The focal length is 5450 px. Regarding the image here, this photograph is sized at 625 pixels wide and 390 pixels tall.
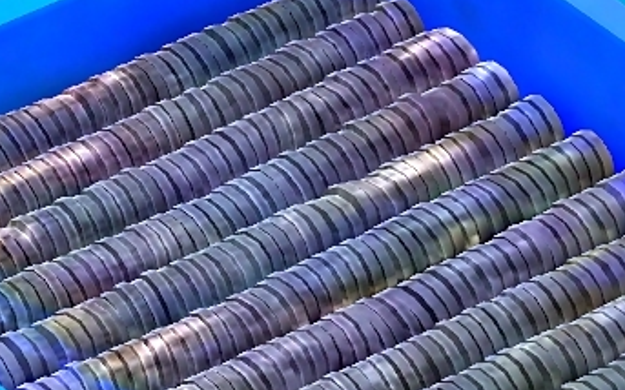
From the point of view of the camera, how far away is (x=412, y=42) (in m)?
1.925

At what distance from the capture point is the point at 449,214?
6.064 ft

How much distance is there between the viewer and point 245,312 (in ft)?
5.921

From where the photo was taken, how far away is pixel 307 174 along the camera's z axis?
73.62 inches

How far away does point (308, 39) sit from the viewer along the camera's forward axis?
1936 mm

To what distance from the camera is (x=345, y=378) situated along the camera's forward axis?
1.778 meters

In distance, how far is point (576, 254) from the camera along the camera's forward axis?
184.5cm

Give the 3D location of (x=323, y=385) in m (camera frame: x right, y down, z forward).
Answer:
(0.004, 0.062, 1.776)

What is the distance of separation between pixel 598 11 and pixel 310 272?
15.5cm

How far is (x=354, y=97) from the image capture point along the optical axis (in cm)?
190.3

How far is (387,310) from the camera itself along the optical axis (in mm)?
1807

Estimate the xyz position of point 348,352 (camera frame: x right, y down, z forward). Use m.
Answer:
(0.012, 0.052, 1.796)

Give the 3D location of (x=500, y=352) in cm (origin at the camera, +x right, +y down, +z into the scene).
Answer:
(6.2, 5.2, 179.2)
